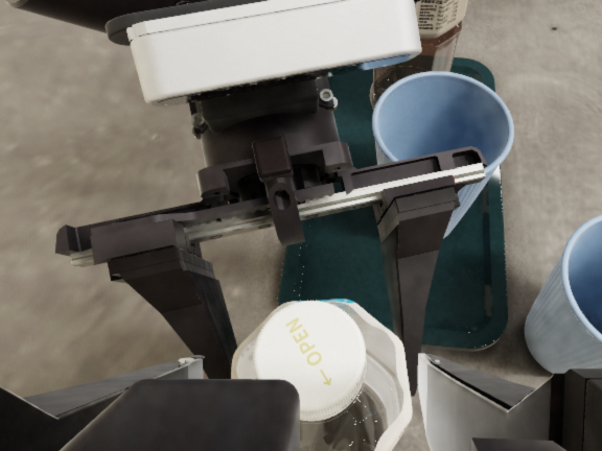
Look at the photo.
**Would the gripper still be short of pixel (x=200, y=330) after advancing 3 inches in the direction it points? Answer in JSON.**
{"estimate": false}

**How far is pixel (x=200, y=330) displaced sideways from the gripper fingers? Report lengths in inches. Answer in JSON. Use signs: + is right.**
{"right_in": -1.8}

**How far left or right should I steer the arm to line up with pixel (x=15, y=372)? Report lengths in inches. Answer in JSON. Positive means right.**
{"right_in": -8.6}

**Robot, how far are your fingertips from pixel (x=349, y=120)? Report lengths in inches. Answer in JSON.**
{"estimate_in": 12.7}

